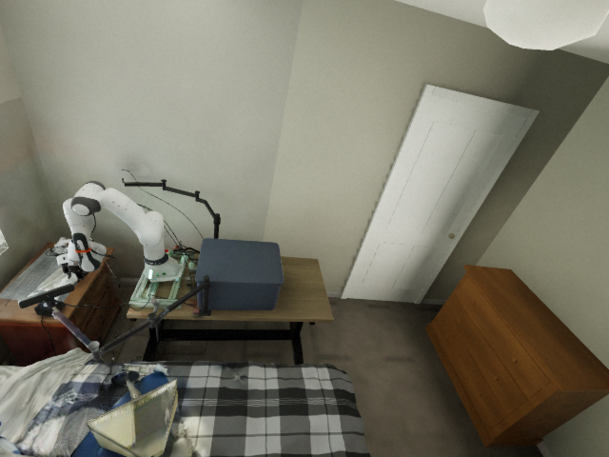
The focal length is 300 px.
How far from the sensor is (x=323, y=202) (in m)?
2.436

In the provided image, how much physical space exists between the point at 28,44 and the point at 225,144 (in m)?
1.159

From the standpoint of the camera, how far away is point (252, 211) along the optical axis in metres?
2.419

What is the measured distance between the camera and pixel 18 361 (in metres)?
1.841

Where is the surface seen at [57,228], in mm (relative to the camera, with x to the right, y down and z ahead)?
(-1908, -4, 2287)

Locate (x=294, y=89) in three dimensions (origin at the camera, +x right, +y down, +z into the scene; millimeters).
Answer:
(-65, -906, 1923)

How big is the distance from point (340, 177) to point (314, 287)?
2.849 ft

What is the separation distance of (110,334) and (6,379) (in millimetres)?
956

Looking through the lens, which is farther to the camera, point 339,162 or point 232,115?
point 339,162

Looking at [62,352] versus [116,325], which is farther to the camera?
[116,325]

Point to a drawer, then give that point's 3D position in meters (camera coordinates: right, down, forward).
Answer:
[93,322], at (-1.453, 0.646, 2.041)

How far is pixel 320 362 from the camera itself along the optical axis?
2448 mm

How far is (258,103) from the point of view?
1950 millimetres

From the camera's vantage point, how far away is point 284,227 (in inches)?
99.90

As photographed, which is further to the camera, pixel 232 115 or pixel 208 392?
pixel 232 115

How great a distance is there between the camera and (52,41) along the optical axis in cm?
165.6

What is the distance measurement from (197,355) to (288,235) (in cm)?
118.6

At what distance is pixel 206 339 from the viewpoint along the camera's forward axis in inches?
89.59
